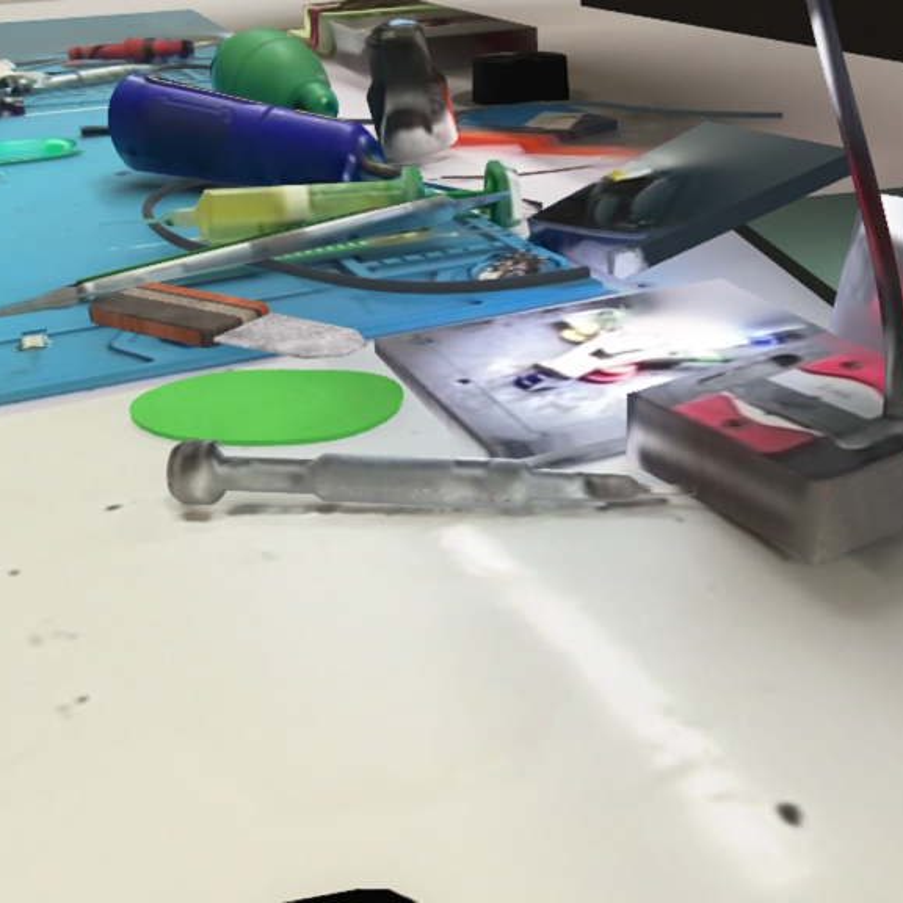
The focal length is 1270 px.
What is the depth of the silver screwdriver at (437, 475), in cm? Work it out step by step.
Actual size ≈ 10.4 cm
Opposite edges: (166, 471), (634, 478)
Apparent size = √((634 - 166)² + (478 - 471)²) = 468 px
Depth = focal length × actual size / apparent size = 1270 × 10.4 / 468 = 28.2 cm
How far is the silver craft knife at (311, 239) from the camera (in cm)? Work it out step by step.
Actual size ≈ 17.4 cm
Opposite edges: (37, 304), (510, 192)
Apparent size = √((510 - 37)² + (304 - 192)²) = 486 px
Depth = focal length × actual size / apparent size = 1270 × 17.4 / 486 = 45.5 cm
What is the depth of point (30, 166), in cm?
61.7
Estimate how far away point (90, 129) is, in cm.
68.4
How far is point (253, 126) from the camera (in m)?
0.535
